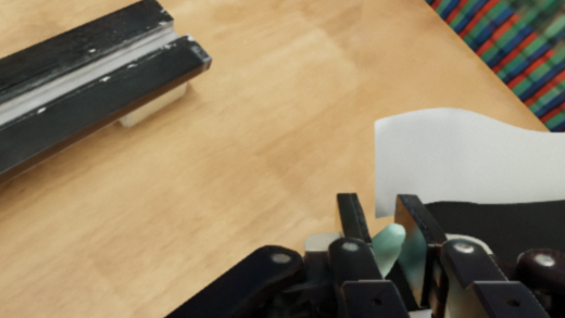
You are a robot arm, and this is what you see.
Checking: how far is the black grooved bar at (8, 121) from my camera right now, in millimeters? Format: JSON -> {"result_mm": 285}
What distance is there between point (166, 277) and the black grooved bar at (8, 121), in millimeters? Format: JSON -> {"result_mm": 138}
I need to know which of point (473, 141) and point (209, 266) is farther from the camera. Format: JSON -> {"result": "point (209, 266)"}
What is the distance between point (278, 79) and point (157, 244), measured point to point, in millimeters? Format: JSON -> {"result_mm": 184}
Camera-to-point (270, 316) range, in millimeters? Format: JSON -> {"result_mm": 121}
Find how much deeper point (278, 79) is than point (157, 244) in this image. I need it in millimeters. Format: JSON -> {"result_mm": 99}
